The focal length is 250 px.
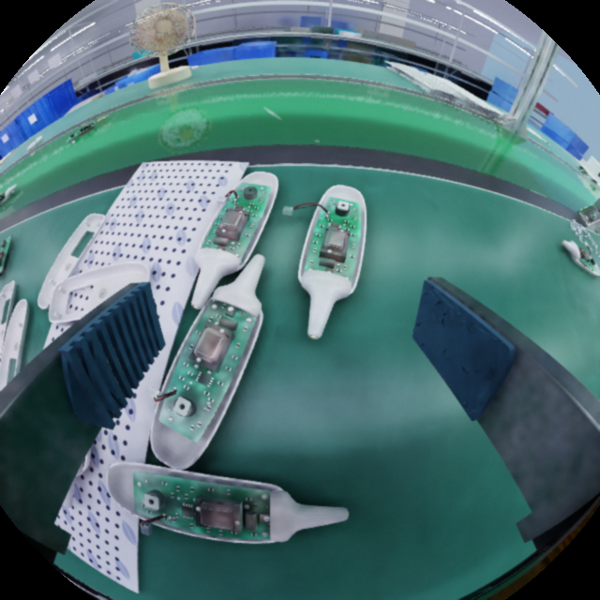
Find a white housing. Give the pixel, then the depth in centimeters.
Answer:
(345, 225), 15.2 centimeters

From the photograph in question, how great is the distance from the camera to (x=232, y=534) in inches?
2.92

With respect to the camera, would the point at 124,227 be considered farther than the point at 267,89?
No

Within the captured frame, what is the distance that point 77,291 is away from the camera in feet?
0.432

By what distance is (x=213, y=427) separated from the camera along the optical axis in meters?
0.102

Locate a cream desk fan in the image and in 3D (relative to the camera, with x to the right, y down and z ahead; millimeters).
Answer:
(162, 79), at (-320, -515, 357)

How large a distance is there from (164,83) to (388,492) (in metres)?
0.756

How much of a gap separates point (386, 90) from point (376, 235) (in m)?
0.425

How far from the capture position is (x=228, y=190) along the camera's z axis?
0.172 metres

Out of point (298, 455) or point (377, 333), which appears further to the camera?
point (377, 333)

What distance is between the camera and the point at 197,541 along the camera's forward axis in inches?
3.00

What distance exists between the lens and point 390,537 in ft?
0.263

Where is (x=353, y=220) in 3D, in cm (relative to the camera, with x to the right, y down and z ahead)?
(3.5, -5.1, 15.4)

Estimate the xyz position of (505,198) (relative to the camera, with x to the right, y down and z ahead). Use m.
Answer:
(0.242, -0.119, 0.207)

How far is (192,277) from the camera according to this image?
0.139 m

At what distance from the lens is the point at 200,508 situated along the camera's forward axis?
0.244 ft

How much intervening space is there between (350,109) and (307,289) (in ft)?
0.990

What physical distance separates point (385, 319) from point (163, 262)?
14.0 centimetres

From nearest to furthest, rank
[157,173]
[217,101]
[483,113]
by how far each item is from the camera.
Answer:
[157,173] < [217,101] < [483,113]
